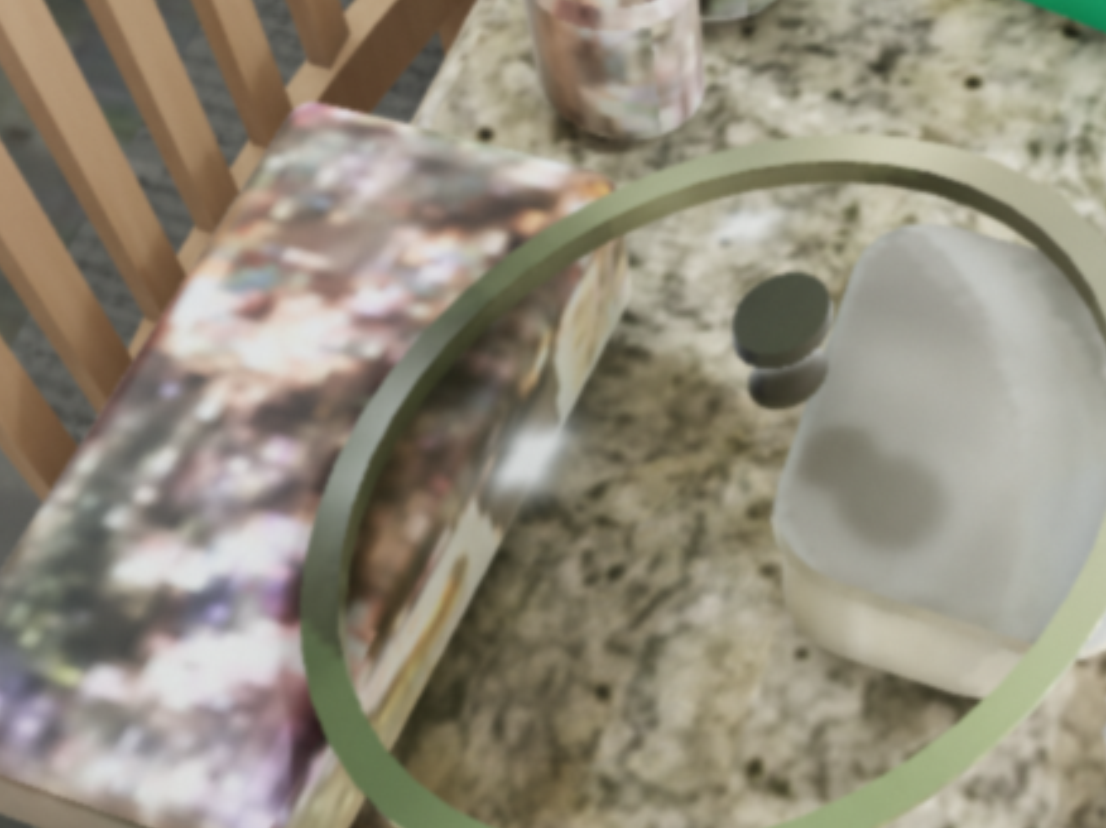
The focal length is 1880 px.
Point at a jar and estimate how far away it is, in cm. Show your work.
Location: (645, 13)
Opposite edges: (530, 40), (701, 40)
Size in the image = 701 - 530 = 171 px
Physical size ≈ 4.8 cm
Depth = focal length × physical size / size in the image = 1880 × 4.8 / 171 = 52.8 cm
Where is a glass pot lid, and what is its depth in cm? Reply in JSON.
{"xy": [710, 637], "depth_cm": 39.4}
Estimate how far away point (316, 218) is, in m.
0.48
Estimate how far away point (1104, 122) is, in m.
0.53
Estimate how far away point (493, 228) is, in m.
0.47
